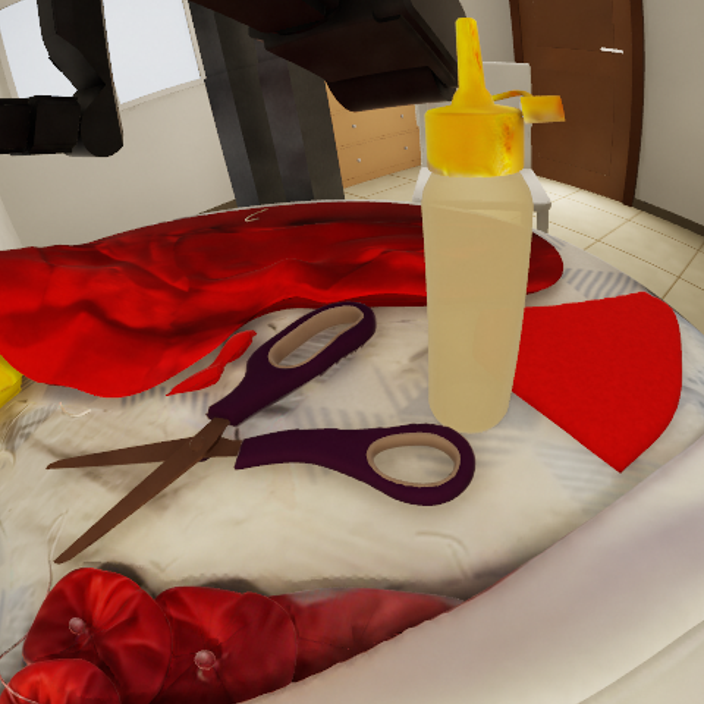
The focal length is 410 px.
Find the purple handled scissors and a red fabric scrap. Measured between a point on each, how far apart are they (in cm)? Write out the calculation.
Purple handled scissors: pixel (355, 453), depth ~ 15.1 cm
Red fabric scrap: pixel (231, 346), depth ~ 21.4 cm
Difference in the image plane ~ 7.6 cm
Depth difference = 21.4 - 15.1 = 6.3 cm
Total distance = sqrt(difference in the image plane**2 + depth difference**2) = sqrt(7.6**2 + 6.3**2) = 9.9 cm
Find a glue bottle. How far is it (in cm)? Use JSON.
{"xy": [473, 299], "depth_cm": 11.7}
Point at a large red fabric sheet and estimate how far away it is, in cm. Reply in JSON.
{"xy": [110, 335], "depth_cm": 23.0}
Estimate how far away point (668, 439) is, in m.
0.133
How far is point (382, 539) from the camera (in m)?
0.132
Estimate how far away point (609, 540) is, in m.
0.092
